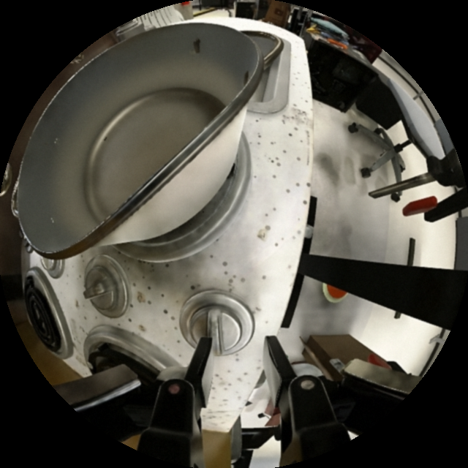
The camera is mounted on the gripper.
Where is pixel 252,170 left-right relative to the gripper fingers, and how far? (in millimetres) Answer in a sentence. The horizontal offset in the image from the tool tip to pixel 252,170 is 10 millimetres to the right.
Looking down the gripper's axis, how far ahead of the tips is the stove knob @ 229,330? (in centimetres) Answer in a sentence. Ignoring sideways offset, the stove knob @ 229,330 is ahead of the fingertips along the tool axis by 1.4 centimetres.
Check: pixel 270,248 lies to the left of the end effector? nope
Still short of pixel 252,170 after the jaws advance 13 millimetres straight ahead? yep
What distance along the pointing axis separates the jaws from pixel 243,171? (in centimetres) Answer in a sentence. In the gripper's forward direction, the gap from the tips to pixel 243,171 measures 1.2 centimetres.
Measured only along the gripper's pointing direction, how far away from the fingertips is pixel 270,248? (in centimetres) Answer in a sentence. To be level with pixel 270,248, the gripper must still advance 2.6 centimetres.
